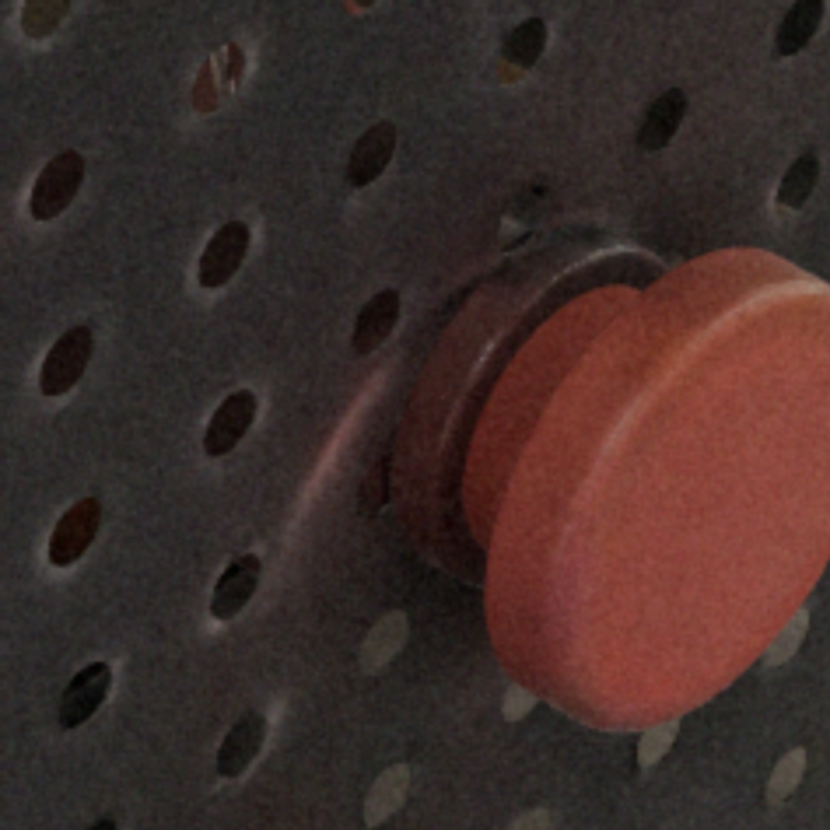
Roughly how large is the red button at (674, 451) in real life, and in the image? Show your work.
Real size ≈ 3.8 cm
Endpoints: (530, 692), (788, 262)
Size in pixels = sqrt((788 - 530)^2 + (692 - 262)^2) = 501 px
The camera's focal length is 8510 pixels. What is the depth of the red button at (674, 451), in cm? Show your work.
Distance from the camera = focal length * real size / size in pixels = 8510 * 3.8 / 501 = 64.5 cm
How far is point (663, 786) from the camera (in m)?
0.697
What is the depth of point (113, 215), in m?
0.597
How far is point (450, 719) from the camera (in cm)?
66.5
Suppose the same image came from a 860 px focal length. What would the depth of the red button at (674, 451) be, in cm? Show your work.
Distance from the camera = focal length * real size / size in pixels = 860 * 3.8 / 501 = 6.5 cm
